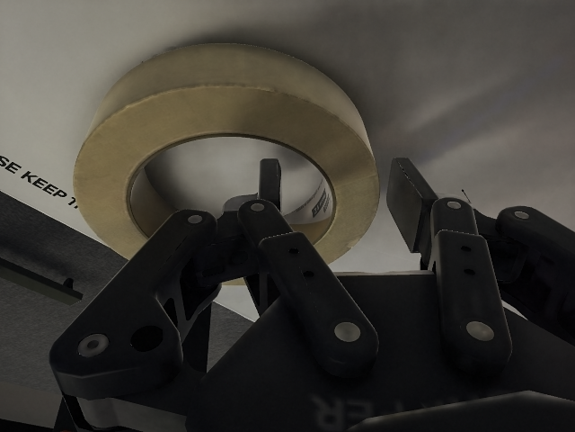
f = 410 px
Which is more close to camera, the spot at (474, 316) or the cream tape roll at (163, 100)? the spot at (474, 316)
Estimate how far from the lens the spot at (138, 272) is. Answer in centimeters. 9.8 cm
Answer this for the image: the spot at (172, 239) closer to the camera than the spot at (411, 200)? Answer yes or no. yes
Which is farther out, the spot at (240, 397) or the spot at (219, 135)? the spot at (219, 135)
